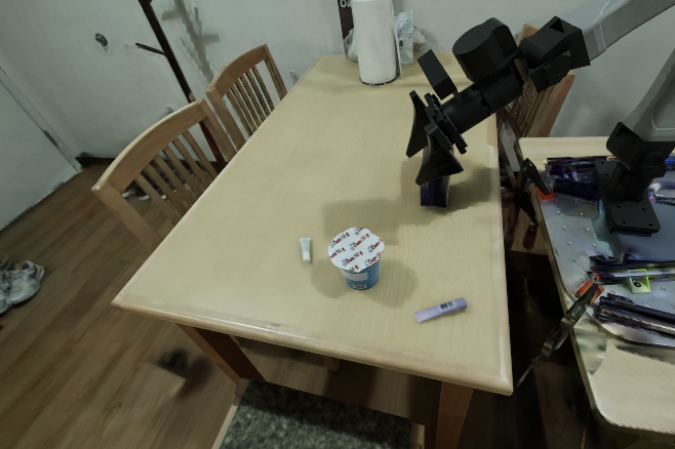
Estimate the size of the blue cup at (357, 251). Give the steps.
True size ≈ 11.2 cm
Edges: (344, 231), (377, 282)
Apparent size = √((377 − 344)² + (282 − 231)²) = 61 px
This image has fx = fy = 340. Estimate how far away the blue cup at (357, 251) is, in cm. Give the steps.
Distance from the camera = focal length × true size ÷ apparent size = 340 × 11.2 ÷ 61 = 62.4 cm
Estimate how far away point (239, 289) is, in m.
0.673
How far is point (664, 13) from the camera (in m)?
1.208
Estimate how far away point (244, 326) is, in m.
0.612
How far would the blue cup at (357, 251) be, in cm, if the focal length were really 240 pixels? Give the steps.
Distance from the camera = focal length × true size ÷ apparent size = 240 × 11.2 ÷ 61 = 44.1 cm
